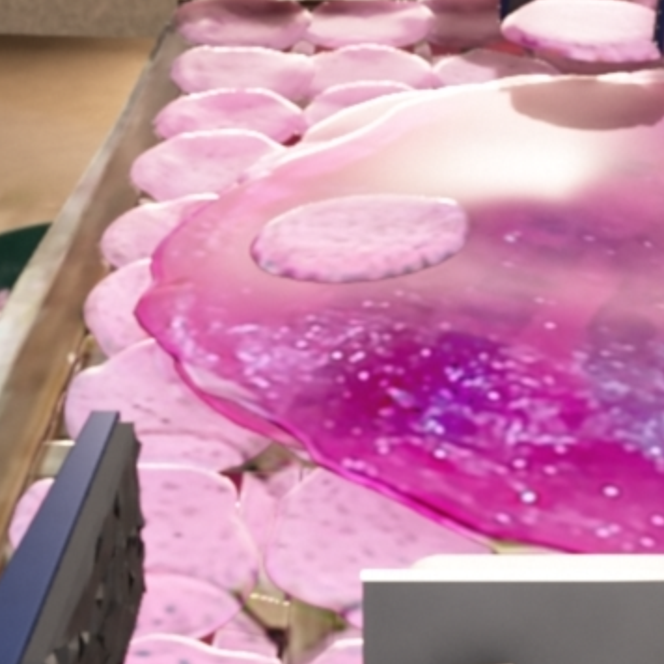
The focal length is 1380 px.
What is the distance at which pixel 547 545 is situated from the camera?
1.278 ft

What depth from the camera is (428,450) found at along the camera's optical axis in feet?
1.38

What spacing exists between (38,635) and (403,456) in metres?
0.29

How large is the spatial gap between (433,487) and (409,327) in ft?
0.25

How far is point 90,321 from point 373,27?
357 mm

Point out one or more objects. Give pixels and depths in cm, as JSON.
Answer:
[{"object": "pink disc", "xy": [599, 28], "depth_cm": 59.3}]

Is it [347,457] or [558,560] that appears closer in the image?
[558,560]

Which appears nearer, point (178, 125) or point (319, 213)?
point (319, 213)

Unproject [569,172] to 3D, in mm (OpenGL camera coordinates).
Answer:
(100, 67, -571)

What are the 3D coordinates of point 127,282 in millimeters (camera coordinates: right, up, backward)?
(-81, 20, -547)

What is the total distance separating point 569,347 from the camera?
17.81 inches

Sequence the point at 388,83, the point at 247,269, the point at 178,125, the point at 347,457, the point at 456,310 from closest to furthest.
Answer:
the point at 347,457 < the point at 456,310 < the point at 247,269 < the point at 178,125 < the point at 388,83

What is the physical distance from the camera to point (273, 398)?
44.3cm

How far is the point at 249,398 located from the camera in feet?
1.46

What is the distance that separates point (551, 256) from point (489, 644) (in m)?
0.45

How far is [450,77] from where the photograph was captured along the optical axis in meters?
0.75

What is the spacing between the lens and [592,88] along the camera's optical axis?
674 millimetres

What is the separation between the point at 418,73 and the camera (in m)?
0.76
